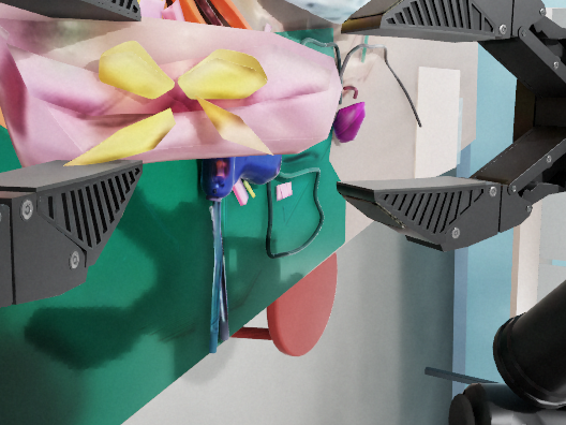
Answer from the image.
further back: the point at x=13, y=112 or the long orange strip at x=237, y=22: the long orange strip at x=237, y=22
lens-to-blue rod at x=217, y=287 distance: 57 cm
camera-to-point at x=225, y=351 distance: 202 cm
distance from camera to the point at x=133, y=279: 49 cm
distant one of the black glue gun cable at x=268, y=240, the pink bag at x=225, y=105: the black glue gun cable
